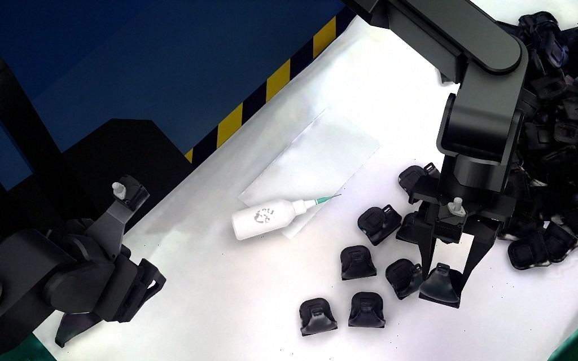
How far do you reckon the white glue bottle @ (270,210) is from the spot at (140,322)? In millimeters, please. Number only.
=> 207
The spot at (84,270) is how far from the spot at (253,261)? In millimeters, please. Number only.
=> 306
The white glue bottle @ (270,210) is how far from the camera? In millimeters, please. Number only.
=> 1101
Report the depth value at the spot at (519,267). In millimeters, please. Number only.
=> 1073
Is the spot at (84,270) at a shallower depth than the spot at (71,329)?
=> Yes
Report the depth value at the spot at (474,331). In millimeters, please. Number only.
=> 1045
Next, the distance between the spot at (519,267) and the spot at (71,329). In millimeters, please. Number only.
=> 537
